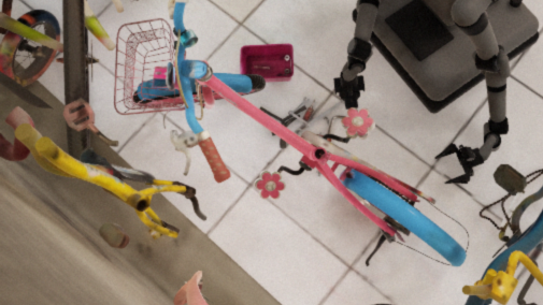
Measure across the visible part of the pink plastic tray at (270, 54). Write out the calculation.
Real size ≈ 19.6 cm
Opposite edges: (239, 64), (293, 62)
Size in pixels = √((293 - 239)² + (64 - 62)²) = 54 px
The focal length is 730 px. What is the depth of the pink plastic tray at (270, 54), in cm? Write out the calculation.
Distance = focal length × real size / size in pixels = 730 × 19.6 / 54 = 265.0 cm
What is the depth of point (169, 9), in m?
1.877
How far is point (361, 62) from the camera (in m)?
2.370
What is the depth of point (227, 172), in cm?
181.4
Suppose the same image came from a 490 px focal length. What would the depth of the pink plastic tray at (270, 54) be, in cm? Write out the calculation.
Distance = focal length × real size / size in pixels = 490 × 19.6 / 54 = 177.9 cm
